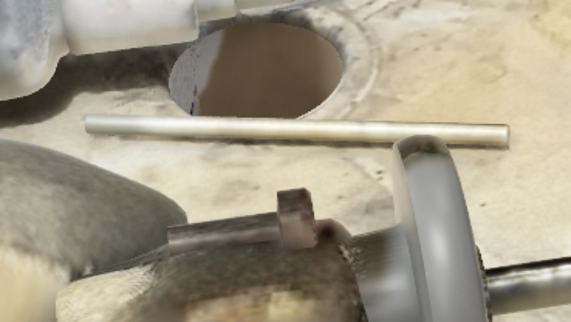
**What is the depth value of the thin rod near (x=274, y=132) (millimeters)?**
439 mm.

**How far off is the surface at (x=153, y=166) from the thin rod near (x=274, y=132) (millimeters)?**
28 mm.

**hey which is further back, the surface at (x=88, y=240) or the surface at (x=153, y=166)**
The surface at (x=153, y=166).

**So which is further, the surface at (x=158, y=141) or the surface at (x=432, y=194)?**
The surface at (x=158, y=141).

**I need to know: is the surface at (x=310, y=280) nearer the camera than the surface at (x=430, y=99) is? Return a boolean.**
True

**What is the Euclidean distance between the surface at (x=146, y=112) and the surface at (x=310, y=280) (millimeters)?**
125 mm.

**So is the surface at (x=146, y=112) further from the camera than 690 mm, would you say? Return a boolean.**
False

